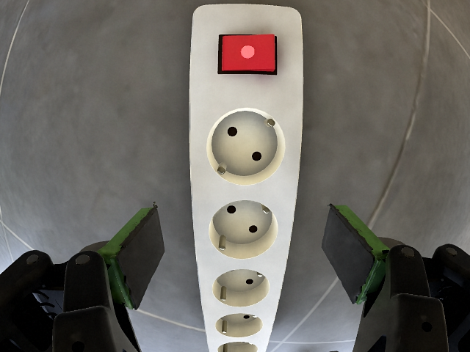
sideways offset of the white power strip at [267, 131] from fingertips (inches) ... right by 0.5
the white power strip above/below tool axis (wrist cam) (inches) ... up by 1.5
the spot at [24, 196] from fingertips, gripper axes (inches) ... left by 9.0; down by 0.5; forward by 1.5
